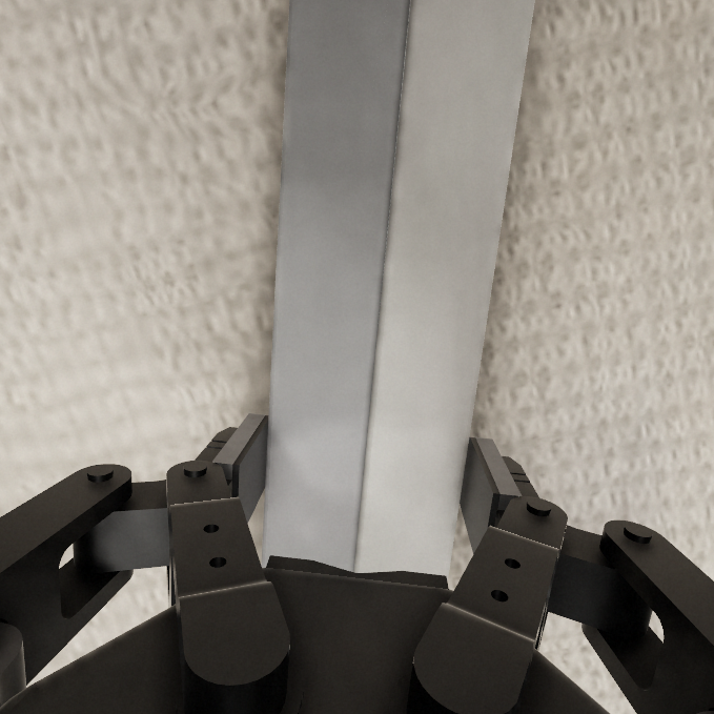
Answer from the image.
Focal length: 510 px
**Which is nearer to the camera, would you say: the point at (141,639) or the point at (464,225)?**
the point at (141,639)

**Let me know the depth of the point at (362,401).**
approx. 0.14 m

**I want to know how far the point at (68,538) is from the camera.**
approx. 0.09 m

